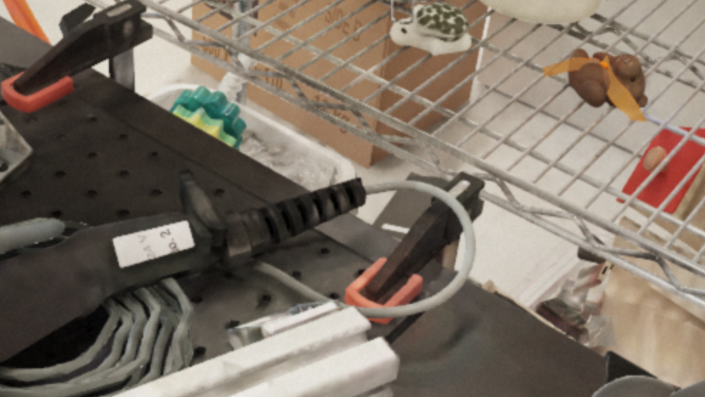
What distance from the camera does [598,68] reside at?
0.88 metres

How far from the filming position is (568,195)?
2003 mm

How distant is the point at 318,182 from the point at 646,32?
760 mm

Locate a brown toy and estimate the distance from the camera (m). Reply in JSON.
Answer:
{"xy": [625, 82], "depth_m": 0.877}

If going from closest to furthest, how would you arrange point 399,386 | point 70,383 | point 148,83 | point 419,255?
point 70,383 → point 399,386 → point 419,255 → point 148,83

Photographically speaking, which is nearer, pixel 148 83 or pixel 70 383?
pixel 70 383

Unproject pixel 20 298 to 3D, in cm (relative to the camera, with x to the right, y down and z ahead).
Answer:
(-15.2, 4.6, 53.2)

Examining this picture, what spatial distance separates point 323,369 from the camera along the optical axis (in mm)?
515

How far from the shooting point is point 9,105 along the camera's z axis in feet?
2.35

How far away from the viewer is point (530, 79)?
7.125 feet

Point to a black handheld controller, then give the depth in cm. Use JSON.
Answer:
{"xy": [65, 271], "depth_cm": 54.9}

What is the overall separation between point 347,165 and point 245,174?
32.74 inches

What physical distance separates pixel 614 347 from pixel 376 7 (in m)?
0.79

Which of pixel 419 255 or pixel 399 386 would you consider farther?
pixel 419 255

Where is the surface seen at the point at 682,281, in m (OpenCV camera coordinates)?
(0.331, 0.083, 1.166)

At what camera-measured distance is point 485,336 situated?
2.027 feet

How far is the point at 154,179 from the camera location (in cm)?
67.5

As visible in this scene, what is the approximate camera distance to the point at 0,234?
564mm

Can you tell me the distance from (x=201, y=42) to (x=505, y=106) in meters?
0.24
